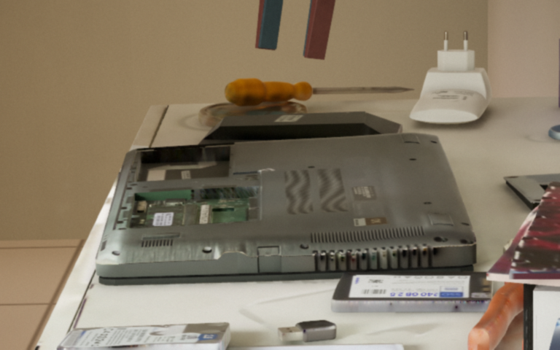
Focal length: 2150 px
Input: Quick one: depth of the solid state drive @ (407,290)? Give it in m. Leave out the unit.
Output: 1.38
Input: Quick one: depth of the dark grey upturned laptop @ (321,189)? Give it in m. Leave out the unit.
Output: 1.59
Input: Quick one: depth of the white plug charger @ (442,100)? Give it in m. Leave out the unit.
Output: 1.94
